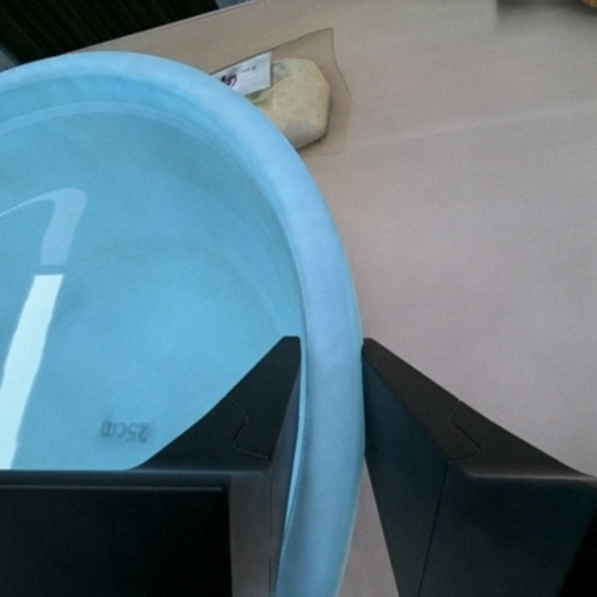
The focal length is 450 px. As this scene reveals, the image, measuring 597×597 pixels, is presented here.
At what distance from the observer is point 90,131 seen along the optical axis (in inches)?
7.25

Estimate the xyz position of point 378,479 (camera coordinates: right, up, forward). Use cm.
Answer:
(1.5, -3.5, 8.6)

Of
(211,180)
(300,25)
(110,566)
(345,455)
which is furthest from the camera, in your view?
(300,25)

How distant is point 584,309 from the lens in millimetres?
236

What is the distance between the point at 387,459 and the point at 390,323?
0.627 feet

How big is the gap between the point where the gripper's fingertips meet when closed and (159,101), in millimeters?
109

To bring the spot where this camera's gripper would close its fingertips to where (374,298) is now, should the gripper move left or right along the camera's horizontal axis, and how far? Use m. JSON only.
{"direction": "right", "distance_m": 0.041}

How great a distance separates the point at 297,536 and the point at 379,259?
0.711 ft

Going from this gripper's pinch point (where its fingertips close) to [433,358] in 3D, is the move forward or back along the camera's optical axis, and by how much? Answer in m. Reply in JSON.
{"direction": "forward", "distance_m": 0.143}

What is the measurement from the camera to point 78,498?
0.033 meters

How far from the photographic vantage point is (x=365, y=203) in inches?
11.81

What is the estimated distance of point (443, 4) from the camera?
0.337 meters

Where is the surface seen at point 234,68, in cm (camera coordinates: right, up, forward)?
(-4.8, 17.3, 33.5)

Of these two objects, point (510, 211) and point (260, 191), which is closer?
point (260, 191)

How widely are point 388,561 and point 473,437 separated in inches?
7.83

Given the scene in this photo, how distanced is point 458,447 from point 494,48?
33.5 centimetres

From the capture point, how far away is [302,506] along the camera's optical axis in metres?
0.086

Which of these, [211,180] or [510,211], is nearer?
[211,180]

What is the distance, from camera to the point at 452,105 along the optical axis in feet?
0.998

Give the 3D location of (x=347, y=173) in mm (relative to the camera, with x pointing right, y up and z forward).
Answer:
(34, 87, 313)

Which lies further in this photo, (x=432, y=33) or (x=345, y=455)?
(x=432, y=33)

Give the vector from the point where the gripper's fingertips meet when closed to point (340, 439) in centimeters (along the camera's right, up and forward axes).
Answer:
(0.3, -1.4, -2.1)

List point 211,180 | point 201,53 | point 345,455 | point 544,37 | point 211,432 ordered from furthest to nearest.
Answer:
point 201,53 > point 544,37 > point 211,180 > point 345,455 > point 211,432

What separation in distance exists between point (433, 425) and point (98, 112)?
0.173m

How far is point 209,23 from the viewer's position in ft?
1.380

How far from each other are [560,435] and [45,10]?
1.045 meters

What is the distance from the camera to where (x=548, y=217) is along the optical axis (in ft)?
0.846
